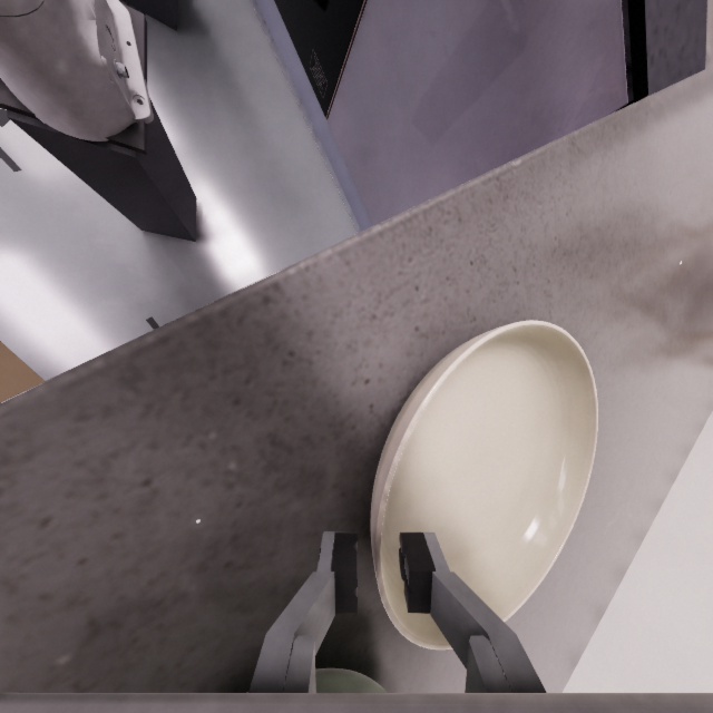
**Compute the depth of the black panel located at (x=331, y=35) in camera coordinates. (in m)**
Around 0.577 m

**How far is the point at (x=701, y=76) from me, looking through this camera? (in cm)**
Around 24.5 cm

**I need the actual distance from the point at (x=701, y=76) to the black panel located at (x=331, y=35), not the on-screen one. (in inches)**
Around 30.4 in

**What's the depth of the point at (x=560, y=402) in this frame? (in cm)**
Around 17.8 cm

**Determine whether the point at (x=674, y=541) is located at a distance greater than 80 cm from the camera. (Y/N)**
N

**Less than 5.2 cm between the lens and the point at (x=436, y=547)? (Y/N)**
N

